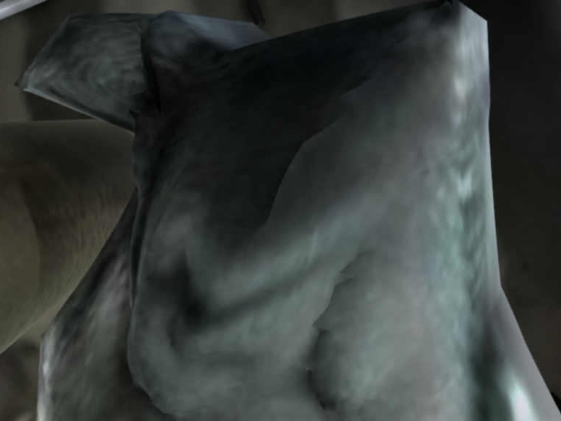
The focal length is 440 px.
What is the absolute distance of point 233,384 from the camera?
7.8 cm

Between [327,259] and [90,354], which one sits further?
[90,354]

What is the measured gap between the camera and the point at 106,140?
0.962 ft

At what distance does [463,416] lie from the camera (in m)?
0.090

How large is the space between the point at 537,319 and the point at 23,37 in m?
0.511

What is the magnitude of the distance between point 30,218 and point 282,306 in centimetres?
14.4

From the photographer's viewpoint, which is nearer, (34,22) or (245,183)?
(245,183)

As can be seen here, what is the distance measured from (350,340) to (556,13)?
408 millimetres

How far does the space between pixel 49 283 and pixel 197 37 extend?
13.1 centimetres

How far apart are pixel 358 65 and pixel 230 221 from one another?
33mm

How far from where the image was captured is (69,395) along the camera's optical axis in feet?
0.303

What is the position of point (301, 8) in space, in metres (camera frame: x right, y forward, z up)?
(0.018, 0.374, 0.171)

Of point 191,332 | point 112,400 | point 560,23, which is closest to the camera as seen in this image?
point 191,332

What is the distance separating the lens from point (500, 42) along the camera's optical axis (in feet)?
1.214

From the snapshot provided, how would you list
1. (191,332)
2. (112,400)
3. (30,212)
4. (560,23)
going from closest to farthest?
(191,332), (112,400), (30,212), (560,23)

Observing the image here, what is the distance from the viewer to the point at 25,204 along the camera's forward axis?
0.174m

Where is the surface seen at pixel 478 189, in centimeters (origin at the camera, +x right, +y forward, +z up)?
(4.7, 10.3, 0.5)

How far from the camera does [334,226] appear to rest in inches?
2.78

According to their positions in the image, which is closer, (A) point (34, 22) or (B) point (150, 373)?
(B) point (150, 373)

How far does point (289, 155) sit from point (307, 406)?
5.0 centimetres

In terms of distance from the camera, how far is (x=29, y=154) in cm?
20.0

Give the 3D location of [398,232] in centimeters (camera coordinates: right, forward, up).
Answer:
(2.1, 7.9, -0.4)

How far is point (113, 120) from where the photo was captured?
0.105 meters
